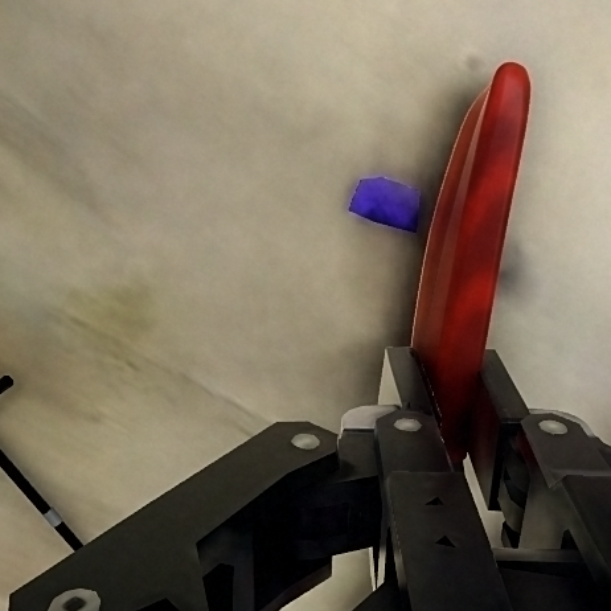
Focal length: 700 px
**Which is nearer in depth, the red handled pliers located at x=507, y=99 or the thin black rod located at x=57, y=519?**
the red handled pliers

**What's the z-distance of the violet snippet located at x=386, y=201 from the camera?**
Approximately 15.9 cm.

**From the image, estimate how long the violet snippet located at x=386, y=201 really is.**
About 1.5 cm.

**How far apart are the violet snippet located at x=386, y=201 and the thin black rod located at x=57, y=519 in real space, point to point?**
Looks like 12.3 cm.

